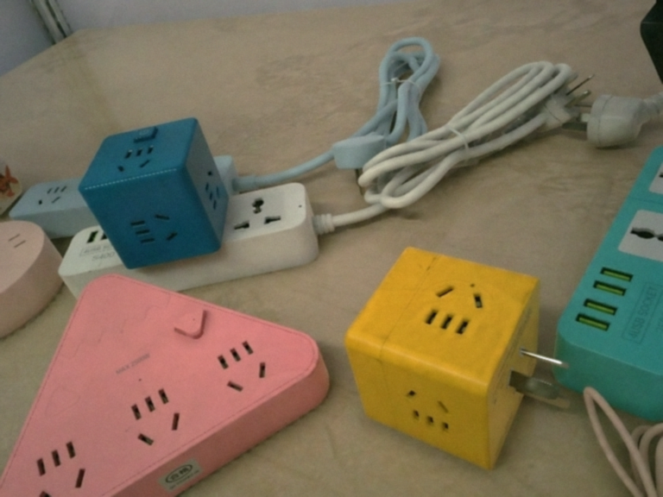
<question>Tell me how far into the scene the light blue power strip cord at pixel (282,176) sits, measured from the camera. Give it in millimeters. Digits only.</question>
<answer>399</answer>
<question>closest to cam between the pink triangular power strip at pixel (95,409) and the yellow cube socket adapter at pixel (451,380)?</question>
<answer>yellow cube socket adapter</answer>
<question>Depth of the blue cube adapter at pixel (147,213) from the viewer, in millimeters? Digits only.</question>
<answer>297</answer>
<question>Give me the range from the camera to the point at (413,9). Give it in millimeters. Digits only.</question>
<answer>651</answer>
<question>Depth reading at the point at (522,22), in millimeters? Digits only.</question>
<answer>555</answer>
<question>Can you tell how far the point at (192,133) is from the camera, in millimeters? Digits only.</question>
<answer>309</answer>
